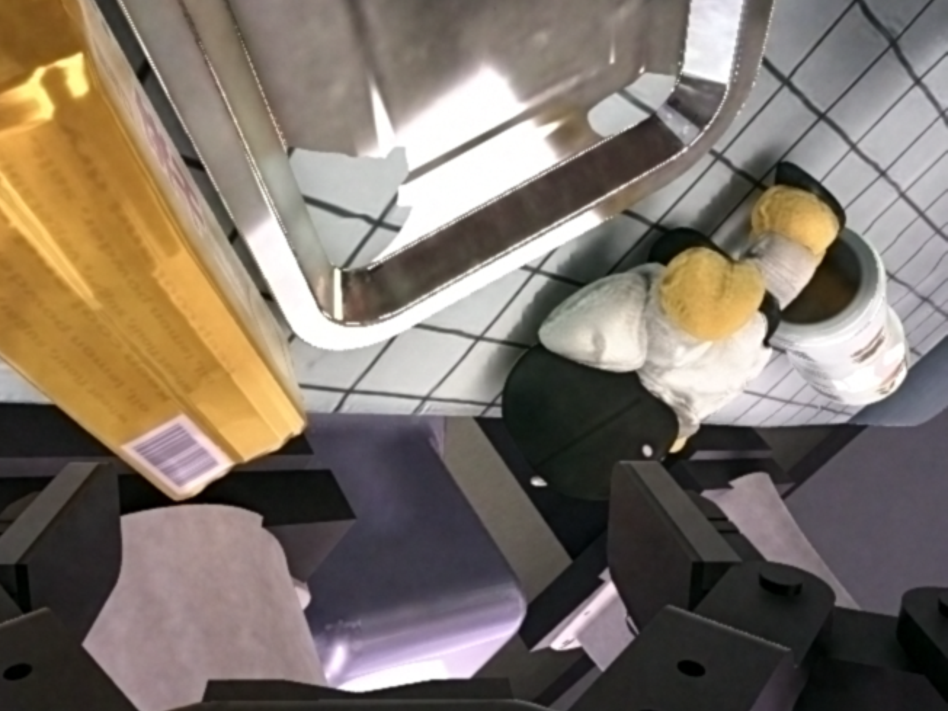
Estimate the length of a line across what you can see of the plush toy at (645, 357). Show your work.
Physical size ≈ 16.1 cm
Edges: (519, 447), (846, 216)
Size in the image = √((846 − 519)² + (447 − 216)²) = 400 px
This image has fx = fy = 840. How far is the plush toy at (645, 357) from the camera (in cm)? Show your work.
Distance = focal length × physical size ÷ size in the image = 840 × 16.1 ÷ 400 = 33.8 cm
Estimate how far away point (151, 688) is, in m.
0.258
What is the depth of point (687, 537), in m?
0.115
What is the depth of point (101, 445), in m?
0.297
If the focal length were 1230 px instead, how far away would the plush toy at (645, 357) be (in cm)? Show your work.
Distance = focal length × physical size ÷ size in the image = 1230 × 16.1 ÷ 400 = 49.5 cm
